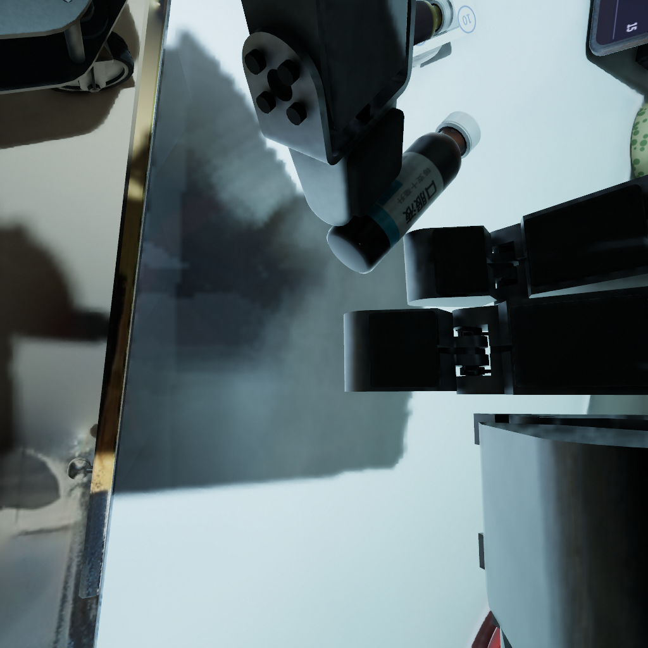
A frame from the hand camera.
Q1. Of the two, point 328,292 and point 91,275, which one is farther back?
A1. It would be point 91,275.

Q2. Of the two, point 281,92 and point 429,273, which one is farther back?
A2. It would be point 429,273.

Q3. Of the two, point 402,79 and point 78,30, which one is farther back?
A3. It would be point 78,30.

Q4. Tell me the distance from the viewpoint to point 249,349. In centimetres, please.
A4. 18.7 centimeters, roughly.

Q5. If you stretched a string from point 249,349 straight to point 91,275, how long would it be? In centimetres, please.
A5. It's about 82.1 centimeters.

